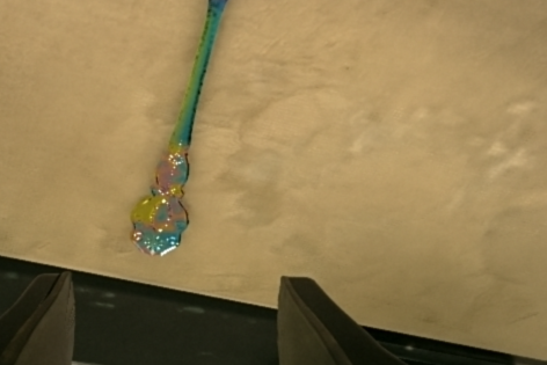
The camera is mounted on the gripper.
1. How far must the arm move sideways so the gripper is aligned with point (330, 179)? (Unit: millimetres)
Right by 63mm
2. how much further forward from the fingertips to point (330, 179)
(Unit: millimetres)
About 142mm
